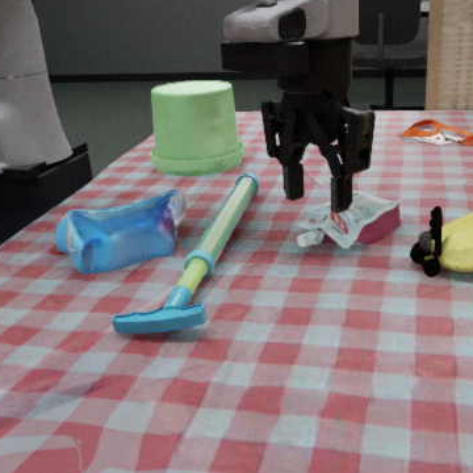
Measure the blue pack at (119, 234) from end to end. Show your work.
True span ~ 14.5 cm
Endpoints: (57, 247), (181, 223)
Span in pixels = sqrt((181 - 57)**2 + (247 - 223)**2) = 126 px
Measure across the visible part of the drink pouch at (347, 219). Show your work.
True span ~ 11.7 cm
Endpoints: (300, 227), (399, 211)
Span in pixels = sqrt((399 - 300)**2 + (227 - 211)**2) = 100 px
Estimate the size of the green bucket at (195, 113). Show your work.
True span ~ 12.8 cm
Endpoints: (153, 128), (237, 128)
Span in pixels = 237 - 153 = 84 px
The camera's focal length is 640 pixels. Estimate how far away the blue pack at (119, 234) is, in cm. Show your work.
Distance = focal length * true span / span in pixels = 640 * 14.5 / 126 = 73.7 cm
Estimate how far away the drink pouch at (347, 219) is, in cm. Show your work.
Distance = focal length * true span / span in pixels = 640 * 11.7 / 100 = 74.9 cm
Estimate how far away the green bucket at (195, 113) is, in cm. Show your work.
Distance = focal length * true span / span in pixels = 640 * 12.8 / 84 = 97.5 cm
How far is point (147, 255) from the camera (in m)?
0.697
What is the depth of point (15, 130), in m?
1.009
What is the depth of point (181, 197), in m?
0.754
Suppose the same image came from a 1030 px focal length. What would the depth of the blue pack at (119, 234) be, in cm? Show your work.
Distance = focal length * true span / span in pixels = 1030 * 14.5 / 126 = 118.5 cm
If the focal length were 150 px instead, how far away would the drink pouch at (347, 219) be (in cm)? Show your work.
Distance = focal length * true span / span in pixels = 150 * 11.7 / 100 = 17.6 cm
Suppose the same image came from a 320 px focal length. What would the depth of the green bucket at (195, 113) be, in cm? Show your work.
Distance = focal length * true span / span in pixels = 320 * 12.8 / 84 = 48.8 cm
